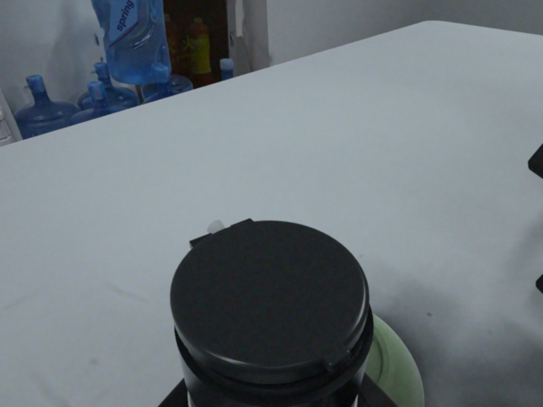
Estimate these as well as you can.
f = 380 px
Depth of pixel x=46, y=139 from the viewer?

Roughly 42.2 cm.

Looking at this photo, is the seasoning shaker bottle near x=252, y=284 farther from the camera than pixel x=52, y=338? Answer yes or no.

No.

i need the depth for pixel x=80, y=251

Somewhere near 27.6 cm.

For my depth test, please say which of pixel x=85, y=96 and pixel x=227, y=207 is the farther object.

Probably pixel x=85, y=96.

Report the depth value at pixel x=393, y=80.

58.7 cm.

